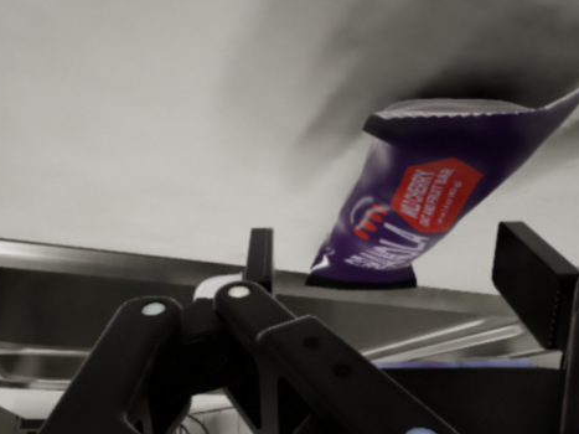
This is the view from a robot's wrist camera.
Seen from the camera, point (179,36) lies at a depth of 117 millimetres.
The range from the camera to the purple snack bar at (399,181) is 146 millimetres.
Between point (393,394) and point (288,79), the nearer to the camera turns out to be point (393,394).
